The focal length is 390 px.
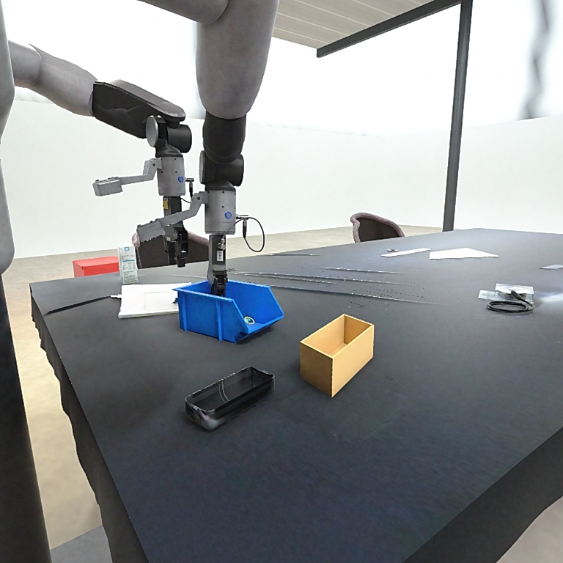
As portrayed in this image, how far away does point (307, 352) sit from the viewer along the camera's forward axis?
1.708 ft

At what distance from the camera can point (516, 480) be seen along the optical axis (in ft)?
1.22

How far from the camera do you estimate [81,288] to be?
106.1 cm

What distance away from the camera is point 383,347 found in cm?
64.1

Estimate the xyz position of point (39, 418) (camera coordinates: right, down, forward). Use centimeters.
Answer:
(-108.2, 61.6, 176.5)

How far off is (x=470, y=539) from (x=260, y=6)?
525 millimetres

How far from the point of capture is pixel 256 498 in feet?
1.09

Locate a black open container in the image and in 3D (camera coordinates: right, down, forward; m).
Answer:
(227, 399), at (-0.066, 0.143, 0.480)

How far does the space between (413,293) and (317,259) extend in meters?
0.54

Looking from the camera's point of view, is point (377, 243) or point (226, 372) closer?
point (226, 372)

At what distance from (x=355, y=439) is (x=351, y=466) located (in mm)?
42

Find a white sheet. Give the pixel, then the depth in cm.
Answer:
(470,253), 152.2 cm

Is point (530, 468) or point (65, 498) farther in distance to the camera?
point (65, 498)

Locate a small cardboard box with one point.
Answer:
[333,363]

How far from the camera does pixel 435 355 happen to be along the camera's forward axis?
0.61 metres

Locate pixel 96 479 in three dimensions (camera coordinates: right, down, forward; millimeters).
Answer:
(-206, 220, 438)

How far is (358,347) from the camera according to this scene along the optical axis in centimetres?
54.9

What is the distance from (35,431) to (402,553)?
6.063ft

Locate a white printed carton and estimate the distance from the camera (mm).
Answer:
(128, 249), 1086 mm

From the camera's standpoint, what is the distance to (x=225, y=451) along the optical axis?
1.284ft

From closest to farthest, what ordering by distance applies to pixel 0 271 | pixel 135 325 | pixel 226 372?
1. pixel 0 271
2. pixel 226 372
3. pixel 135 325

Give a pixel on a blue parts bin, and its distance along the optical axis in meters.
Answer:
[198,307], 0.700 meters
